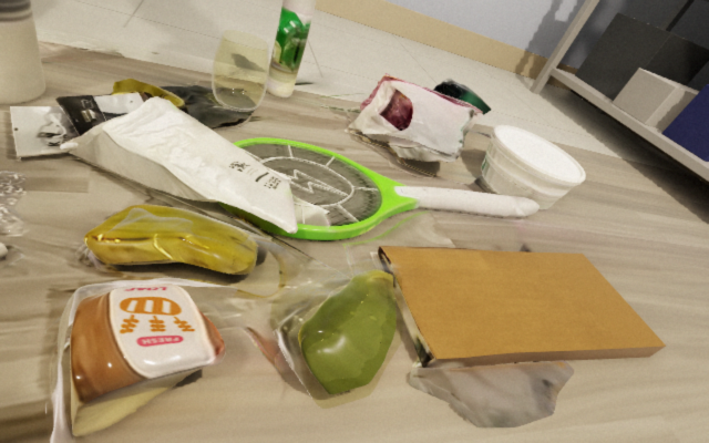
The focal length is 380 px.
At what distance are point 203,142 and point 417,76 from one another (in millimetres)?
902

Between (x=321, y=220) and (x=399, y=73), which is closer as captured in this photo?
(x=321, y=220)

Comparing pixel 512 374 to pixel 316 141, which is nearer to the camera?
pixel 512 374

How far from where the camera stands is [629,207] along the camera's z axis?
0.90m

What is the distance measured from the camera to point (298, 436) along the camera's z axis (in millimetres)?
284

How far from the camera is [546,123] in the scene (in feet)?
4.08

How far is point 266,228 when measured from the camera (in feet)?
1.41

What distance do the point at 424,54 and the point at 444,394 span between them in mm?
1343

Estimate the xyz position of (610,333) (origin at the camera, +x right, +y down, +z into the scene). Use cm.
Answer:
(31.0, 13.6, 45.9)

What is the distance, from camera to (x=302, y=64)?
902 millimetres

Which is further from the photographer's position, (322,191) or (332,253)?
(322,191)

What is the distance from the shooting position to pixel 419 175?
2.193 feet

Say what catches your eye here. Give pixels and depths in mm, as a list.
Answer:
- clear drinking glass [243, 58]: 557 mm
- brown cardboard box [546, 308]: 456 mm
- white elongated packaging [149, 131]: 397 mm

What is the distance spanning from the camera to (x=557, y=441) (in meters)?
0.35

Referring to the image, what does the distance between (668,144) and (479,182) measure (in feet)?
2.49

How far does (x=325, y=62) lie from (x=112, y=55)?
1.599ft

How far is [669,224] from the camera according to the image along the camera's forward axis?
0.90 metres

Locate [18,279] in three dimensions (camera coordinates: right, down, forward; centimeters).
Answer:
(-26.9, 4.6, 30.4)
